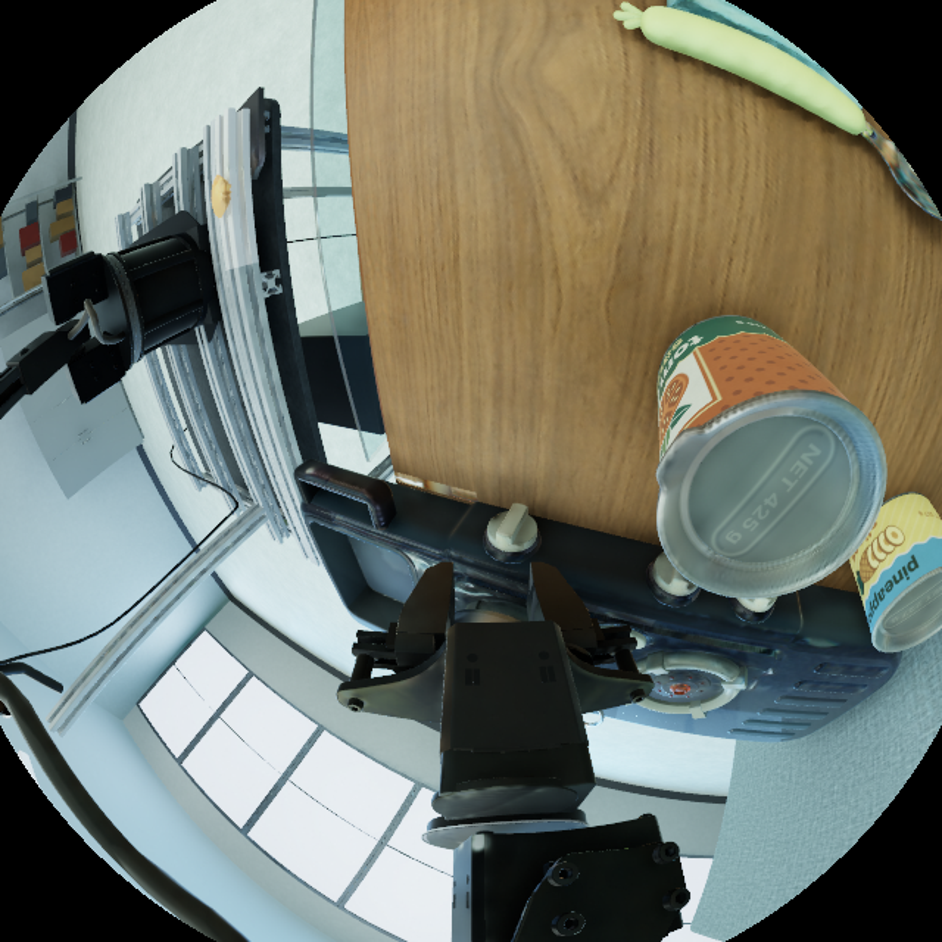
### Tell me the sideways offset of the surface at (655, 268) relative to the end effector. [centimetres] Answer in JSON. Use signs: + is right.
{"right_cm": 6.4}

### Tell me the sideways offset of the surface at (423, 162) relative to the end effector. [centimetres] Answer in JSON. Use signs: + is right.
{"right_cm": -3.1}

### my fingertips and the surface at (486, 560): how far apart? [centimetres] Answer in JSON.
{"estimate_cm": 3.5}

